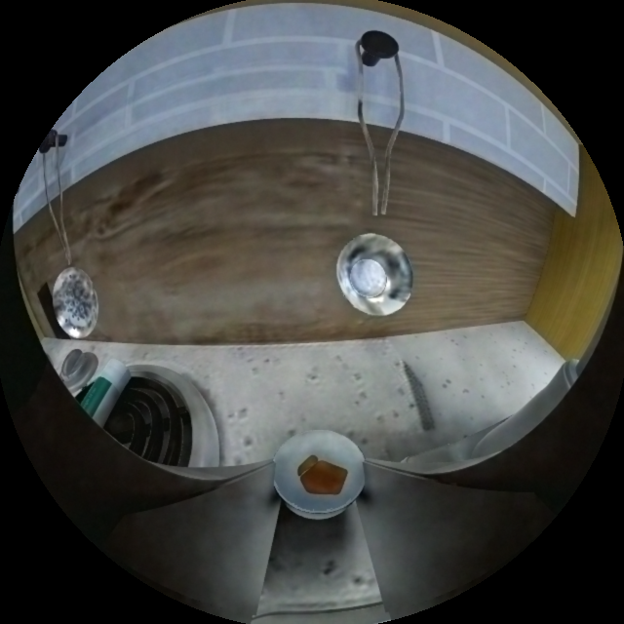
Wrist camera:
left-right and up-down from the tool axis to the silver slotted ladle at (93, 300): Left: 14.9 cm, up: 7.4 cm.
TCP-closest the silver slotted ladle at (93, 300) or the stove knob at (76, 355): The silver slotted ladle.
